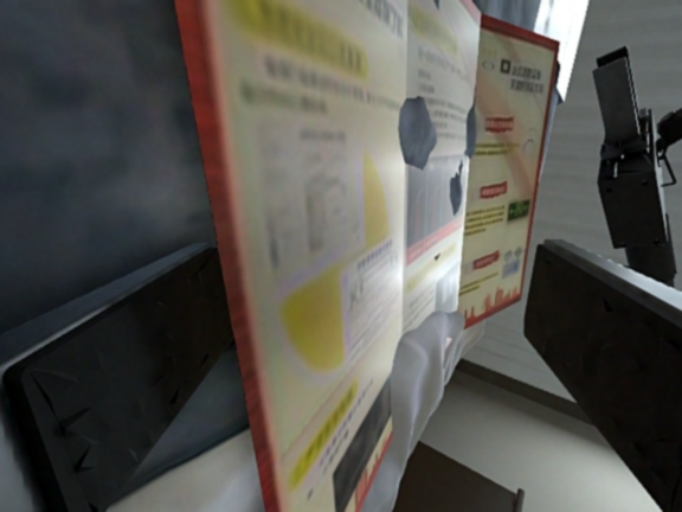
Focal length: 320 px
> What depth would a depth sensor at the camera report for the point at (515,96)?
The point at (515,96) sits about 207 mm away.
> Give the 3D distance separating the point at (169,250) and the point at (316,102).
It's about 46 mm.
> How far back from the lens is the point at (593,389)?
49 mm from the camera.
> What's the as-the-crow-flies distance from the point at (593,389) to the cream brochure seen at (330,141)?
It comes to 73 mm.
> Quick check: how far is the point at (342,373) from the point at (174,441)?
Around 46 mm.
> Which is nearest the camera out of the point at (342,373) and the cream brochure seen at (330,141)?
The cream brochure seen at (330,141), by the look of it.
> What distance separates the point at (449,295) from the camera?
211 mm or so.
